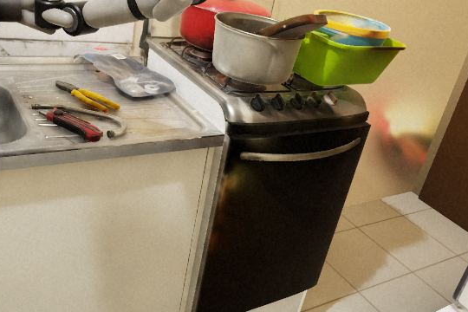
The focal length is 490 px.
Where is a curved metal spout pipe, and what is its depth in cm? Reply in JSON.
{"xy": [51, 107], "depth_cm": 113.1}
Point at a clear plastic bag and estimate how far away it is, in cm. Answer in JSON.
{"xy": [122, 69], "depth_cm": 139.6}
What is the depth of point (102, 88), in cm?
131.5
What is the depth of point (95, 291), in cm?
122.3
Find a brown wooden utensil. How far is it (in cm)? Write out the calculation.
Location: (290, 26)
Edges: (267, 36), (326, 16)
Size in pixels = sqrt((326 - 267)**2 + (36 - 16)**2) = 62 px
Real size ~ 15.5 cm
Depth = focal length * real size / size in pixels = 490 * 15.5 / 62 = 122.5 cm
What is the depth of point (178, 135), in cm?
112.4
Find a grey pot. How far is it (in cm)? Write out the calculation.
Location: (273, 67)
Edges: (214, 39), (295, 59)
Size in pixels = sqrt((295 - 214)**2 + (59 - 39)**2) = 83 px
Real size ~ 21.1 cm
Depth = focal length * real size / size in pixels = 490 * 21.1 / 83 = 124.6 cm
